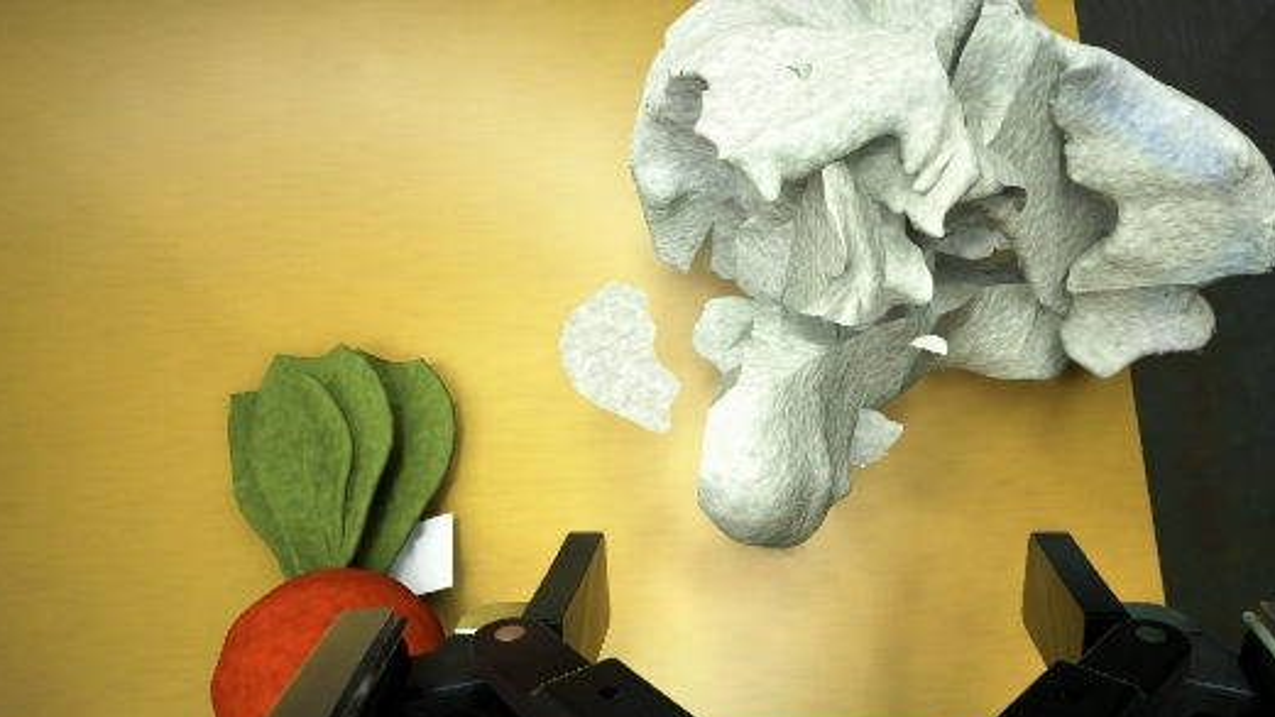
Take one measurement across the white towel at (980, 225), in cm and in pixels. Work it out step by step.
Physical span ≈ 14.6 cm
Opposite edges: (722, 278), (1270, 167)
Span in pixels = √((1270 - 722)² + (278 - 167)²) = 559 px
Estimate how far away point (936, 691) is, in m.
0.32
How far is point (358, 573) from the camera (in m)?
0.27
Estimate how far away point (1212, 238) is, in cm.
24.5
